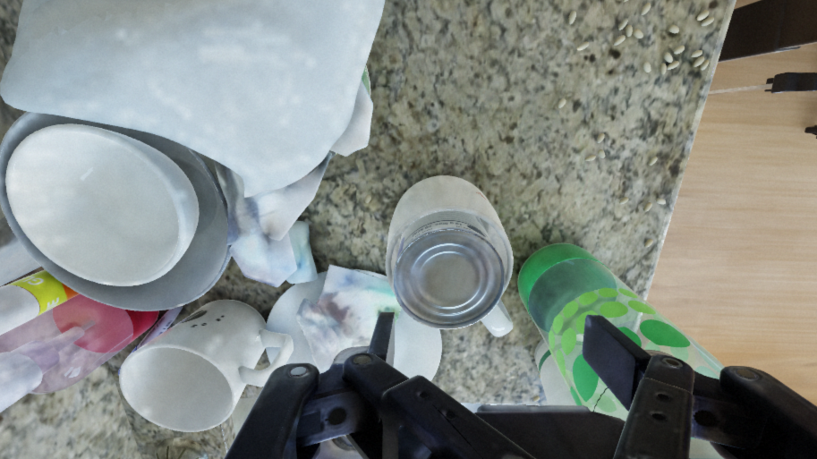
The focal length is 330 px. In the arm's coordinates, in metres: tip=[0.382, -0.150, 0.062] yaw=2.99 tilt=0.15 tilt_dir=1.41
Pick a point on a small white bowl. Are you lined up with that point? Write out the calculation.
Small white bowl: pixel (97, 182)
Where the gripper would land: (470, 268)
Gap right in the picture ≈ -0.317 m
Gap up in the picture ≈ 0.034 m
Picture right, in the arm's axes = (cos(yaw), sin(yaw)) = (cos(2.99), sin(2.99)) = (-0.989, 0.151)
Picture up, in the arm's axes = (-sin(yaw), cos(yaw)) = (-0.151, -0.989)
Move = gap right * picture right + gap up * picture up = -0.317 * (-0.989, 0.151) + 0.034 * (-0.151, -0.989) = (0.308, -0.081) m
Goal = tip + move = (0.382, -0.150) + (0.308, -0.081) = (0.690, -0.231) m
Length of the move = sqrt(0.308^2 + (-0.081)^2) = 0.318 m
Lined up (within 0.02 m)? 0.318 >= 0.02, so no
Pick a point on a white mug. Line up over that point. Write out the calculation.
White mug: pixel (191, 392)
Where the gripper would land: (470, 268)
Gap right in the picture ≈ -0.258 m
Gap up in the picture ≈ -0.168 m
Picture right, in the arm's axes = (cos(yaw), sin(yaw)) = (cos(2.99), sin(2.99)) = (-0.989, 0.151)
Picture up, in the arm's axes = (-sin(yaw), cos(yaw)) = (-0.151, -0.989)
Move = gap right * picture right + gap up * picture up = -0.258 * (-0.989, 0.151) + (-0.168) * (-0.151, -0.989) = (0.281, 0.127) m
Goal = tip + move = (0.382, -0.150) + (0.281, 0.127) = (0.663, -0.023) m
Length of the move = sqrt(0.281^2 + 0.127^2) = 0.308 m
Lined up before the move (within 0.02 m)? 0.308 >= 0.02, so no
